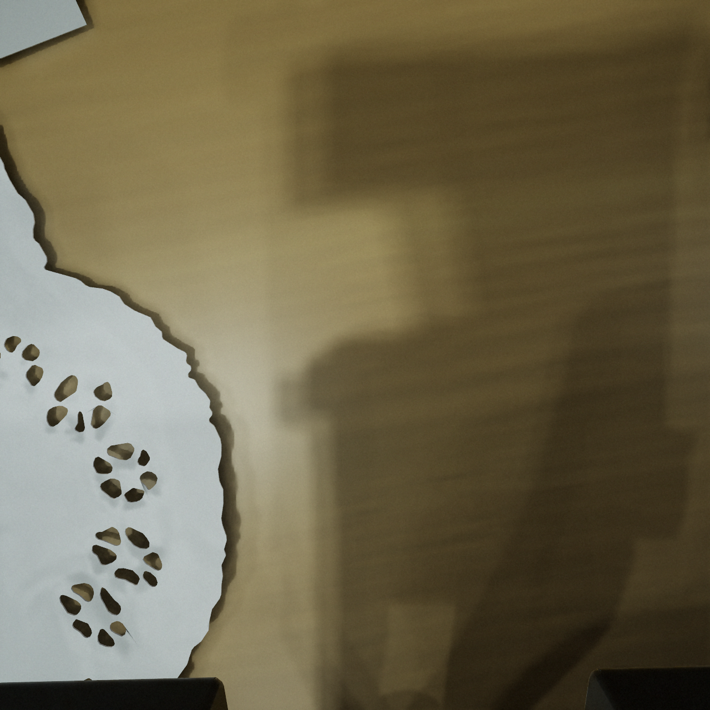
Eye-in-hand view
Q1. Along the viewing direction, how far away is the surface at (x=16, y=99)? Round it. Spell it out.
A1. Twelve centimetres.

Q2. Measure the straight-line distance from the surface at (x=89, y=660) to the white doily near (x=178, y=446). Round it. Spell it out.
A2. Five centimetres.

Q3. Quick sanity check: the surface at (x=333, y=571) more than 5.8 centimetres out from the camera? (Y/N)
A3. Y.

